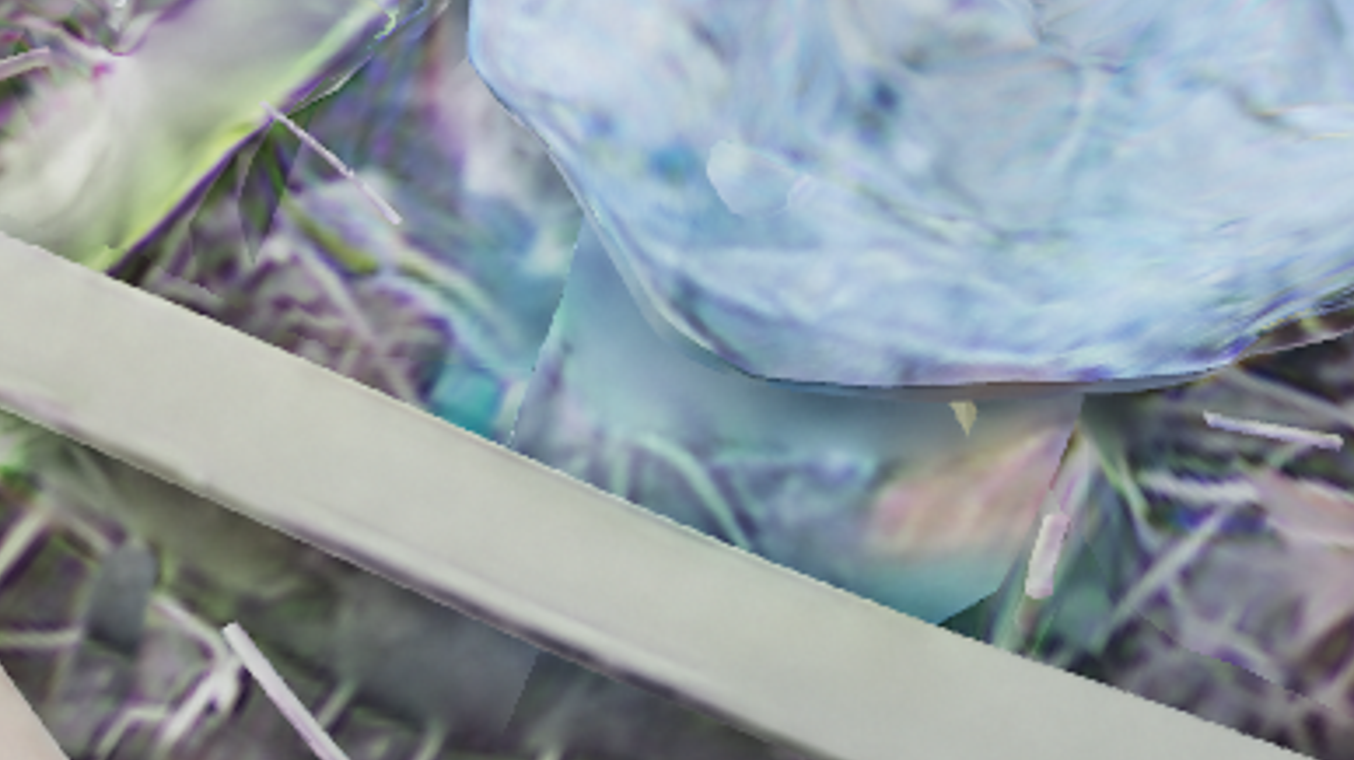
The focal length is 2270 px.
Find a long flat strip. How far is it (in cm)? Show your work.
Location: (99, 355)
Endpoints: (430, 598), (493, 441)
Apparent size = √((493 − 430)² + (598 − 441)²) = 169 px
Real size ≈ 2.7 cm
Distance from the camera = focal length × real size / apparent size = 2270 × 2.7 / 169 = 36.3 cm
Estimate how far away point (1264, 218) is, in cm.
35.0
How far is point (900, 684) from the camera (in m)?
0.345
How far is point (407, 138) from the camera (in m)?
0.415
